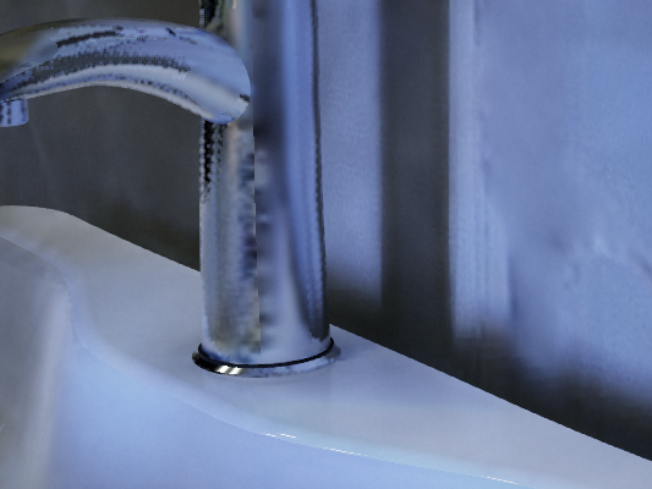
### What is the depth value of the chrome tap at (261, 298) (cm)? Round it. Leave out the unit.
101

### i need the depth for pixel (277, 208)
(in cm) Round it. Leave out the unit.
100

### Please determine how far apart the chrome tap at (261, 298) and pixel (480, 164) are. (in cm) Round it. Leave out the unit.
9

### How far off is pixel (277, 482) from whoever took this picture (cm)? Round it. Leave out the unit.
96

